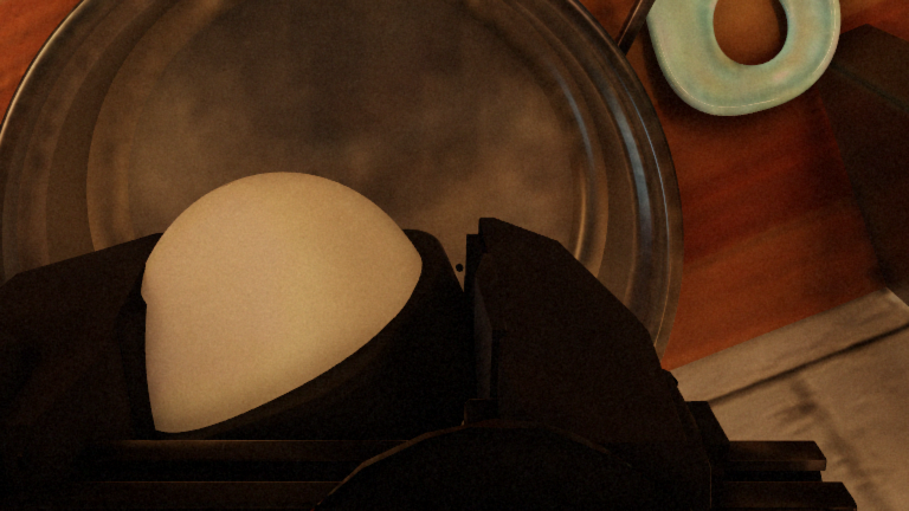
<question>How far is the light green brush seen at 810,37 from the end effector fingertips?
A: 8 centimetres
B: 16 centimetres</question>
<answer>A: 8 centimetres</answer>
